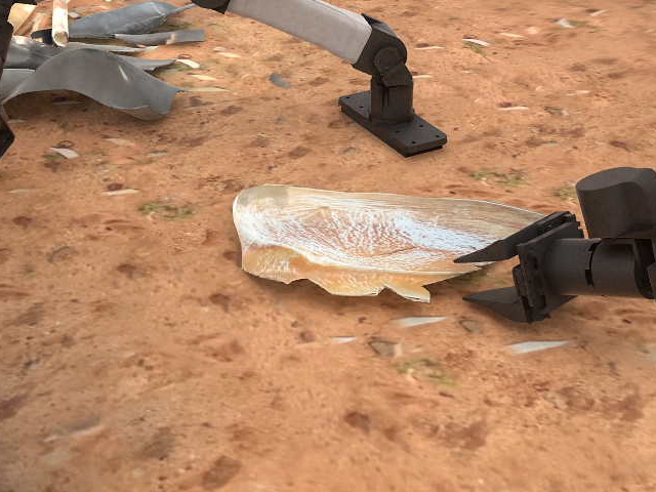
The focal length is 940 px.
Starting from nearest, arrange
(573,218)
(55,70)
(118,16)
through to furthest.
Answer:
(573,218) < (55,70) < (118,16)

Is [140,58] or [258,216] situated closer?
[258,216]

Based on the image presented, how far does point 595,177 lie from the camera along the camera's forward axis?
878 millimetres

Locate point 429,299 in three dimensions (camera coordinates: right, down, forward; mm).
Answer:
(106, 56, 970)

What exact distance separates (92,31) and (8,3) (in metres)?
0.572

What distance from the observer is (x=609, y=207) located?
2.773 feet

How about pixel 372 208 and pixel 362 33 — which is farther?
pixel 362 33

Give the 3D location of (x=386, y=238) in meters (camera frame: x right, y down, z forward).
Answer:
(0.070, -0.009, 1.110)

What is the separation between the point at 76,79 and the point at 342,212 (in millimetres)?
472

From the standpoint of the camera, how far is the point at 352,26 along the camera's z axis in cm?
125.9

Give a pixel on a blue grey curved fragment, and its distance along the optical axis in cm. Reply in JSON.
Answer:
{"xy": [127, 24], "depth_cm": 171.5}

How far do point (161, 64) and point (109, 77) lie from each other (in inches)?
8.15

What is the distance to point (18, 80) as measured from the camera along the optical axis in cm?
145.2

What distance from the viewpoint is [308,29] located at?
125.3 cm

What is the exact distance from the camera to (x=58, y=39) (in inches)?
62.40

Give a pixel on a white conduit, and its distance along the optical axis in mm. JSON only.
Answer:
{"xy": [62, 14], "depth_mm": 1675}

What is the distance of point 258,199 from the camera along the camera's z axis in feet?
3.694

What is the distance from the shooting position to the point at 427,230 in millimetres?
1131

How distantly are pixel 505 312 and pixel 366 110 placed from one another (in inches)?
20.55
